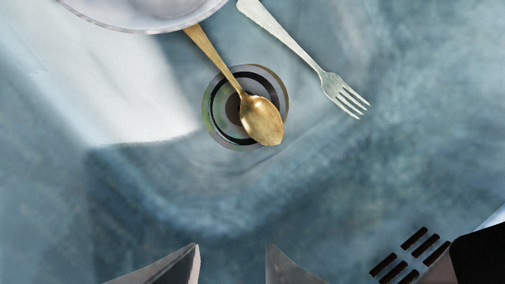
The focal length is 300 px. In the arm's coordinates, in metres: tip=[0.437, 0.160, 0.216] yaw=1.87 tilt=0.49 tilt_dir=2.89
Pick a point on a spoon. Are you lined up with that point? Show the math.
Spoon: at (268, 130)
Spot straight below the gripper: (191, 152)
Offset right in the image ≈ 0.081 m
Offset up in the image ≈ 0.020 m
Image right, in the arm's axes = (cos(yaw), sin(yaw)) = (cos(1.87), sin(1.87)) = (-0.295, 0.956)
Image up, in the arm's axes = (-sin(yaw), cos(yaw)) = (-0.956, -0.295)
Move = offset right * image right + offset up * image up = 0.081 * (-0.295, 0.956) + 0.020 * (-0.956, -0.295) = (-0.043, 0.072) m
Goal = tip + move = (0.437, 0.160) + (-0.043, 0.072) = (0.394, 0.232) m
Distance to move = sqrt((-0.043)^2 + 0.072^2) = 0.084 m
Lined up (within 0.02 m)? 0.084 >= 0.02, so no
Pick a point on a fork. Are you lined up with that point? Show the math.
Fork: at (260, 16)
Spot straight below the gripper: (191, 152)
Offset right in the image ≈ 0.070 m
Offset up in the image ≈ 0.133 m
Image right, in the arm's axes = (cos(yaw), sin(yaw)) = (cos(1.87), sin(1.87)) = (-0.295, 0.956)
Image up, in the arm's axes = (-sin(yaw), cos(yaw)) = (-0.956, -0.295)
Move = offset right * image right + offset up * image up = 0.070 * (-0.295, 0.956) + 0.133 * (-0.956, -0.295) = (-0.148, 0.028) m
Goal = tip + move = (0.437, 0.160) + (-0.148, 0.028) = (0.289, 0.188) m
Distance to move = sqrt((-0.148)^2 + 0.028^2) = 0.151 m
Lined up (within 0.02 m)? 0.151 >= 0.02, so no
